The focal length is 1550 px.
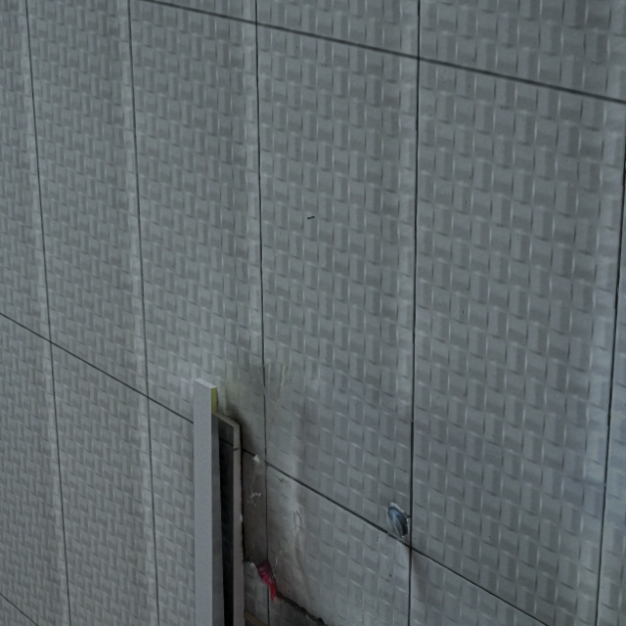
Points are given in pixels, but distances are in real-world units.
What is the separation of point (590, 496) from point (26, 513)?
1.684 m

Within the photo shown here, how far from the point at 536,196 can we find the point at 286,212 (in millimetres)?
525

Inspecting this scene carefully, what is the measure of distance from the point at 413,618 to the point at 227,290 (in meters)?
0.598

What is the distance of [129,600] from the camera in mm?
3000

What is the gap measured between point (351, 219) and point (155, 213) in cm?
53.2

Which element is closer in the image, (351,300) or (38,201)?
(351,300)

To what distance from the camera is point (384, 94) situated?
2066 millimetres

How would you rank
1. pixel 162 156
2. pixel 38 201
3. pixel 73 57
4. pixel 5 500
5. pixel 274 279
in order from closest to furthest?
pixel 274 279 < pixel 162 156 < pixel 73 57 < pixel 38 201 < pixel 5 500

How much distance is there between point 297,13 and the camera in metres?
2.177

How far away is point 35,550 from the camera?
10.838 feet

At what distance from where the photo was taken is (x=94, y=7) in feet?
8.583

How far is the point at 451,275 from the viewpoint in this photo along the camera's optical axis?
6.689 feet

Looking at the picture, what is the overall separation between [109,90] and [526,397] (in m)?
1.029

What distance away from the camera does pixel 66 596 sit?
323.2 cm

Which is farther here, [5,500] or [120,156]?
[5,500]

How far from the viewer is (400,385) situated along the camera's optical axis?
217.7cm

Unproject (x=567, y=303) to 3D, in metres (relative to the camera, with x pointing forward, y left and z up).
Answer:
(1.880, -0.309, 0.011)

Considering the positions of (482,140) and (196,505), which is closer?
(482,140)

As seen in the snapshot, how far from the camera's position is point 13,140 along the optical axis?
2.965 meters

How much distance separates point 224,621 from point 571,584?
2.969 feet

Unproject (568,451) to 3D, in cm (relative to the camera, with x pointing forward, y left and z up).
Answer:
(193.5, -31.9, -17.3)

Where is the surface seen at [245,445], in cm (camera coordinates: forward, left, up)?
(253.8, 11.0, -21.7)

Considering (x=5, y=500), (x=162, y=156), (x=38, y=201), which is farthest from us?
(x=5, y=500)
